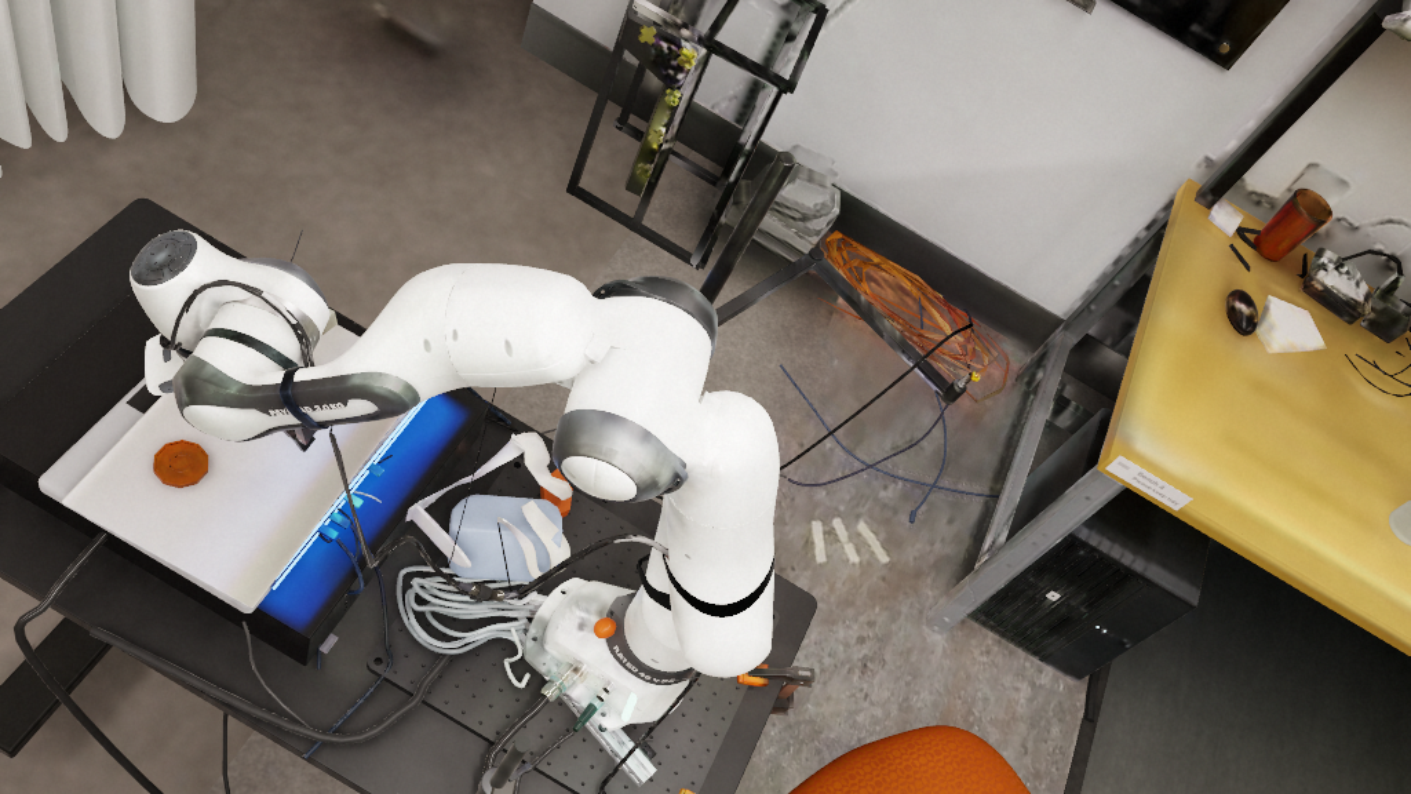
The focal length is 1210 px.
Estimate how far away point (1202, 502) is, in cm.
215.9
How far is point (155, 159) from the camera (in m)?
2.764
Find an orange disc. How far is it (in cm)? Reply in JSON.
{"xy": [168, 462], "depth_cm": 145.6}
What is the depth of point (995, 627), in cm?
275.3
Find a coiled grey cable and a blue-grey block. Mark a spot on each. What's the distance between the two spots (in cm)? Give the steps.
Coiled grey cable: at (460, 614), depth ~ 158.7 cm
Blue-grey block: at (481, 536), depth ~ 158.5 cm
Difference in the image plane ~ 10.5 cm
Depth difference = 158.7 - 158.5 = 0.2 cm
Total distance = sqrt(difference in the image plane**2 + depth difference**2) = sqrt(10.5**2 + 0.2**2) = 10.5 cm
